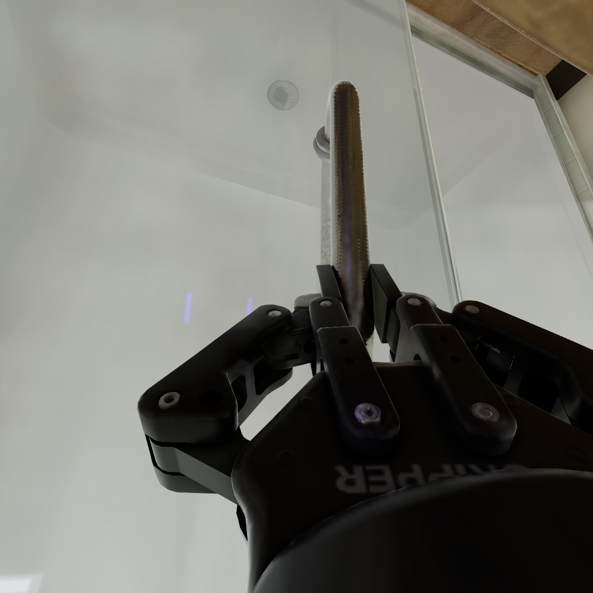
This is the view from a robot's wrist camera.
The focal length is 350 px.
(1) So how far away from us is the spot at pixel (536, 32) in this picture?
Solution: Approximately 41.7 cm
(2) How much extra distance from the camera does the spot at pixel (577, 45) have compared with the spot at pixel (446, 387)?
Solution: Approximately 34.5 cm
(3) The spot at pixel (488, 459) or the spot at pixel (352, 124): which one is nearer the camera?
Solution: The spot at pixel (488, 459)
(4) Check if the spot at pixel (252, 447) is closer to camera than the spot at pixel (458, 342).
Solution: Yes
(5) If I drew a straight line from the spot at pixel (536, 32) to the spot at pixel (252, 447), how long would it be?
Solution: Approximately 57.0 cm
(6) how far between the spot at pixel (352, 124) and the spot at pixel (446, 387)
Solution: Approximately 16.8 cm
